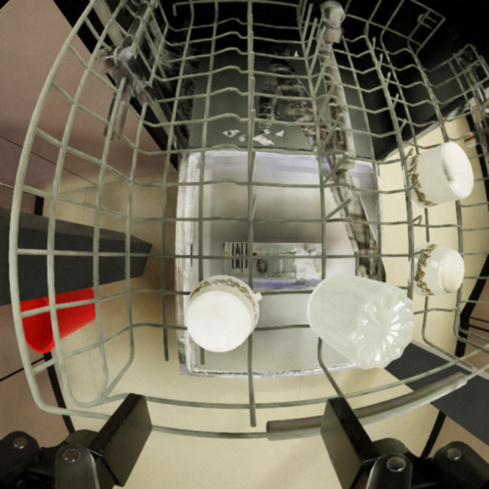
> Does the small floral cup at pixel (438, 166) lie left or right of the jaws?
right
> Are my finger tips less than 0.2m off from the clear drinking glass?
yes
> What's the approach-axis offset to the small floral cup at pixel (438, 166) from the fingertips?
about 0.080m
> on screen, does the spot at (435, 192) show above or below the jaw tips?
above
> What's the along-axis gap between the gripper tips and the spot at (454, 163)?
about 0.072m
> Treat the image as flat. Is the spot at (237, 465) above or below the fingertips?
below
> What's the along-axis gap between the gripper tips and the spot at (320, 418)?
about 0.049m
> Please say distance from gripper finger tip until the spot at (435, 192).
about 0.262m
